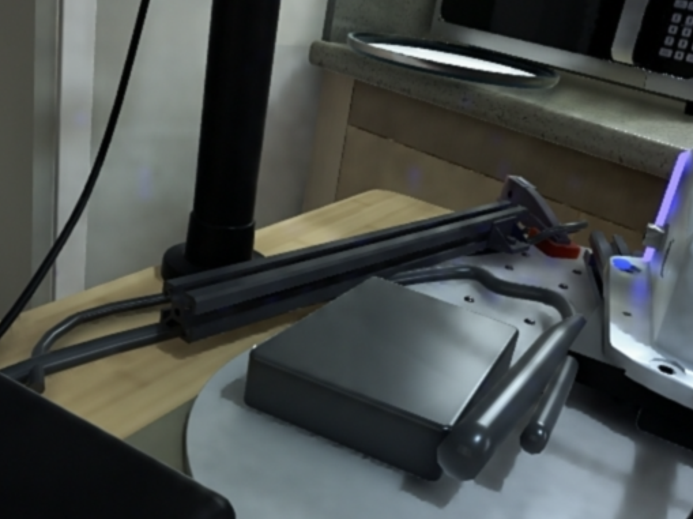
what is distance of the spot at <255, 368> to the camera
I need it in cm. Answer: Roughly 32.3 cm.
So how far away from us is the spot at <372, 266> in this picture? I need it in cm. Answer: Roughly 47.4 cm.
I want the one farther from the camera, the spot at <332, 486> or the spot at <75, 229>. Answer: The spot at <75, 229>.
the camera and the dark grey box at pixel <387, 375> more than 20 cm apart? Answer: Yes.
